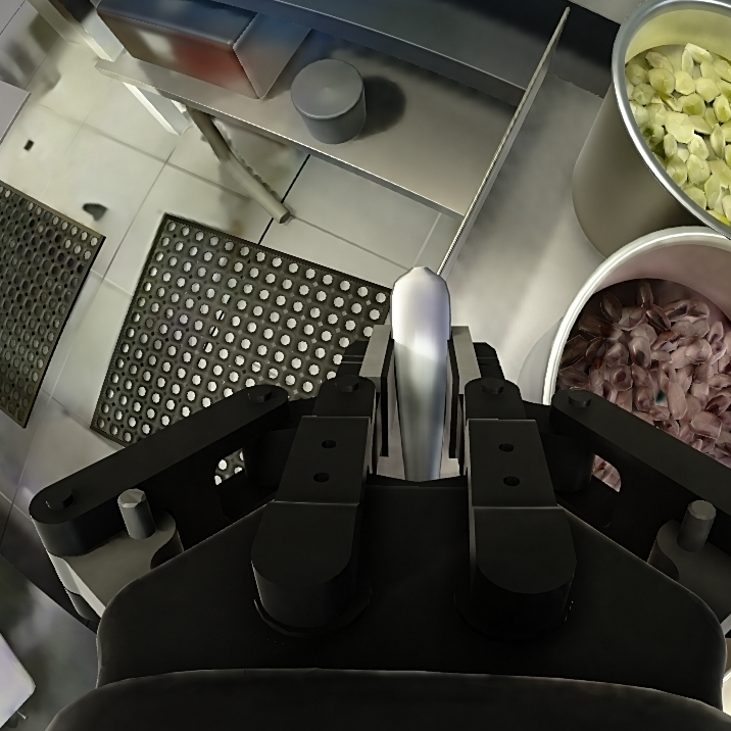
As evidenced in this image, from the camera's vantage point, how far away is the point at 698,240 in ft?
0.52

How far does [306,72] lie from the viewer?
64.4cm

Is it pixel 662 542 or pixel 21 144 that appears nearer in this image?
pixel 662 542

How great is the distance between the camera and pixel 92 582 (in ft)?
0.24

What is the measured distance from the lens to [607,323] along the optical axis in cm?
20.1

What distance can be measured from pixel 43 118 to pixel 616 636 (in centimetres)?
156.0

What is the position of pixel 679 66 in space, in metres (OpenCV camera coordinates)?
(0.143, -0.133, 0.188)

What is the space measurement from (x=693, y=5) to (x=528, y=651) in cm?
24.5

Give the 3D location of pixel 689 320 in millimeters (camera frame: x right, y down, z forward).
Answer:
(138, -17, 200)

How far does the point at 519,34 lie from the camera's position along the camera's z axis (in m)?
0.37

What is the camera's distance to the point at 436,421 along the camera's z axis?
0.14 meters

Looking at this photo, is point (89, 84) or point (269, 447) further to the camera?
point (89, 84)

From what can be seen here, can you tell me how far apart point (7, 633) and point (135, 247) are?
2.690 feet

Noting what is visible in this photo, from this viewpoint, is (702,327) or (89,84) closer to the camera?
(702,327)

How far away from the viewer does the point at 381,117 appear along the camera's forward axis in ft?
2.37

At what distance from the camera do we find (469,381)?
120mm

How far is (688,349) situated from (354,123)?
23.82 inches
